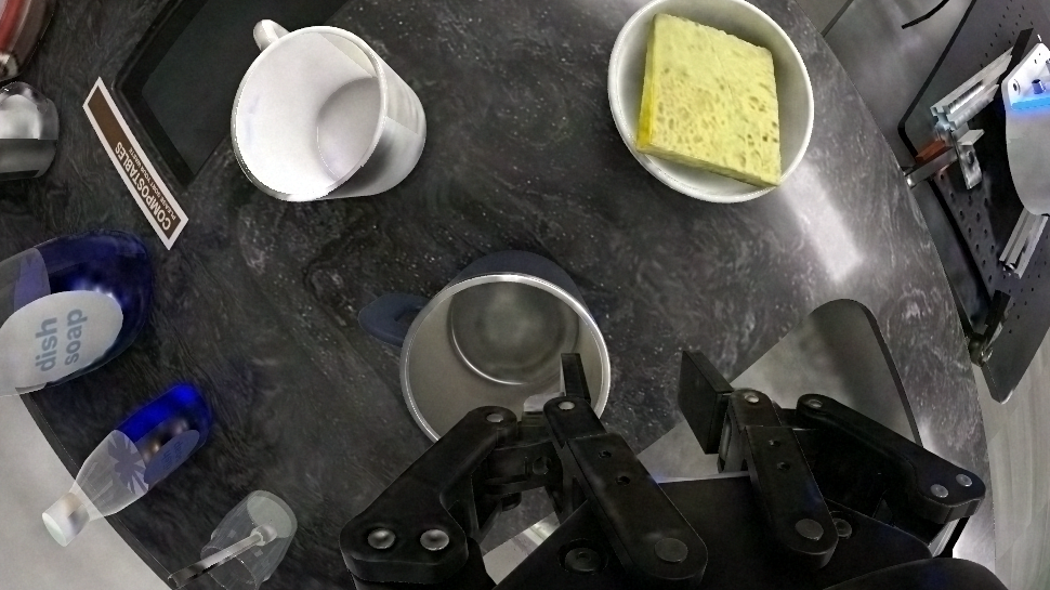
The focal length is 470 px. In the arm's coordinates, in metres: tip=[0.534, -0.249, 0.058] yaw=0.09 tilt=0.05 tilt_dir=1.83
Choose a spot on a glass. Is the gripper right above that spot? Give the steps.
Glass: pixel (250, 526)
Going straight down, the gripper lands at: (589, 301)
Offset right in the picture ≈ -0.245 m
Offset up in the picture ≈ -0.160 m
Picture right, in the arm's axes = (cos(yaw), sin(yaw)) = (cos(0.09), sin(0.09)) = (0.996, 0.090)
Picture up, in the arm's axes = (-sin(yaw), cos(yaw)) = (-0.090, 0.996)
Move = offset right × picture right + offset up × picture up = -0.245 × (0.996, 0.090) + (-0.160) × (-0.090, 0.996) = (-0.230, -0.181) m
New position = tip + move = (0.534, -0.249) + (-0.230, -0.181) = (0.304, -0.430) m
Distance to move = √((-0.230)² + (-0.181)²) = 0.293 m
Lined up (within 0.02 m)? 0.293 ≥ 0.02, so no
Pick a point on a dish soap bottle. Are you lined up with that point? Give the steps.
Dish soap bottle: pixel (58, 282)
Going straight down, the gripper lands at: (589, 301)
Offset right in the picture ≈ -0.328 m
Offset up in the picture ≈ 0.038 m
Picture right, in the arm's axes = (cos(yaw), sin(yaw)) = (cos(0.09), sin(0.09)) = (0.996, 0.090)
Picture up, in the arm's axes = (-sin(yaw), cos(yaw)) = (-0.090, 0.996)
Move = offset right × picture right + offset up × picture up = -0.328 × (0.996, 0.090) + 0.038 × (-0.090, 0.996) = (-0.330, 0.008) m
New position = tip + move = (0.534, -0.249) + (-0.330, 0.008) = (0.204, -0.241) m
Distance to move = √((-0.330)² + 0.008²) = 0.330 m
Lined up (within 0.02 m)? 0.330 ≥ 0.02, so no
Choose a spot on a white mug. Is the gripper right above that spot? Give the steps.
White mug: pixel (336, 128)
Going straight down, the gripper lands at: (589, 301)
Offset right in the picture ≈ -0.155 m
Offset up in the picture ≈ 0.111 m
Picture right, in the arm's axes = (cos(yaw), sin(yaw)) = (cos(0.09), sin(0.09)) = (0.996, 0.090)
Picture up, in the arm's axes = (-sin(yaw), cos(yaw)) = (-0.090, 0.996)
Move = offset right × picture right + offset up × picture up = -0.155 × (0.996, 0.090) + 0.111 × (-0.090, 0.996) = (-0.164, 0.097) m
New position = tip + move = (0.534, -0.249) + (-0.164, 0.097) = (0.370, -0.152) m
Distance to move = √((-0.164)² + 0.097²) = 0.191 m
Lined up (within 0.02 m)? 0.191 ≥ 0.02, so no
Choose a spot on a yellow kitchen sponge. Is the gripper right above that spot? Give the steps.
Yellow kitchen sponge: pixel (716, 83)
Going straight down, the gripper lands at: (589, 301)
Offset right in the picture ≈ 0.059 m
Offset up in the picture ≈ 0.125 m
Picture right, in the arm's axes = (cos(yaw), sin(yaw)) = (cos(0.09), sin(0.09)) = (0.996, 0.090)
Picture up, in the arm's axes = (-sin(yaw), cos(yaw)) = (-0.090, 0.996)
Move = offset right × picture right + offset up × picture up = 0.059 × (0.996, 0.090) + 0.125 × (-0.090, 0.996) = (0.048, 0.130) m
New position = tip + move = (0.534, -0.249) + (0.048, 0.130) = (0.582, -0.119) m
Distance to move = √(0.048² + 0.130²) = 0.139 m
Lined up (within 0.02 m)? 0.139 ≥ 0.02, so no
